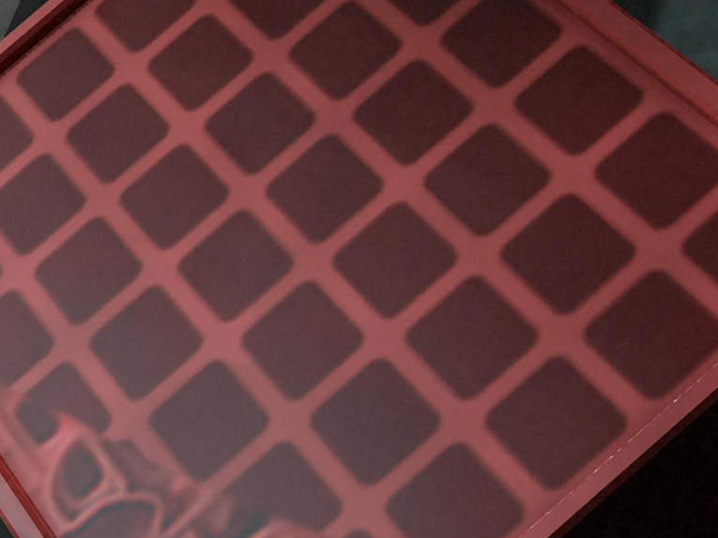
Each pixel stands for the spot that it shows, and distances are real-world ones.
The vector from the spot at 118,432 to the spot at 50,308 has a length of 8 cm.
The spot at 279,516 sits 83 cm from the camera.
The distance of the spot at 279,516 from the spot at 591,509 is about 12 cm.
